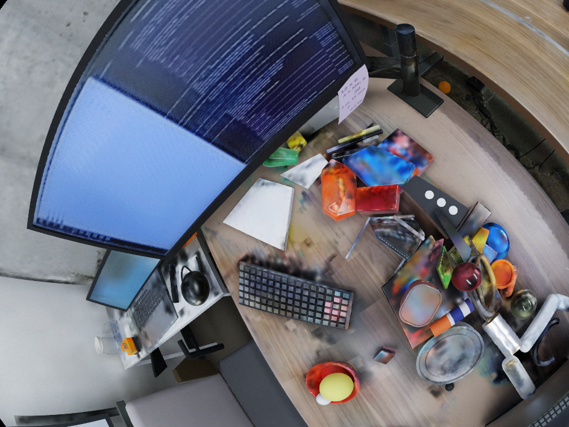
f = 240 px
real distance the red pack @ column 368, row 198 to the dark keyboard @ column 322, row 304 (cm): 23
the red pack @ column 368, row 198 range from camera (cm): 45
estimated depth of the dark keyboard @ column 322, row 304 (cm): 48
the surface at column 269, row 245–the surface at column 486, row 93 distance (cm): 148
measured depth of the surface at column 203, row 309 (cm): 70
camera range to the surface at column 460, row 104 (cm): 104
